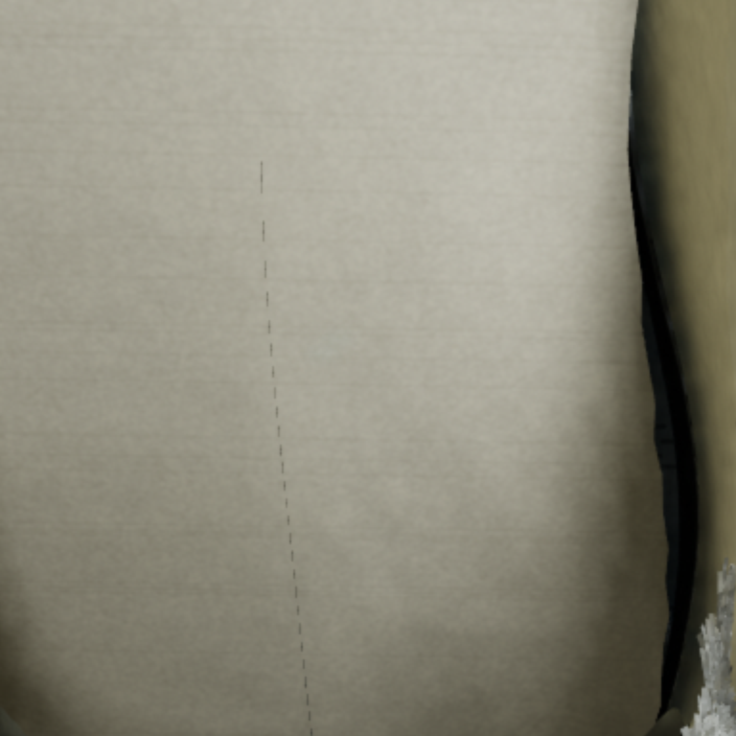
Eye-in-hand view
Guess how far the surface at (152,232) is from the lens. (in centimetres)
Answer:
16.6 centimetres
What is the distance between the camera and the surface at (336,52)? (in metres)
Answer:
0.155 metres
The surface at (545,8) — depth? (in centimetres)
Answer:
15.3 centimetres
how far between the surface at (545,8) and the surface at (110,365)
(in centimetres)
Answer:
5.6 centimetres
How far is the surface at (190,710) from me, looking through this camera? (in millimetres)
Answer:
199 millimetres
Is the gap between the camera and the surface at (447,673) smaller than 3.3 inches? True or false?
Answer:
False
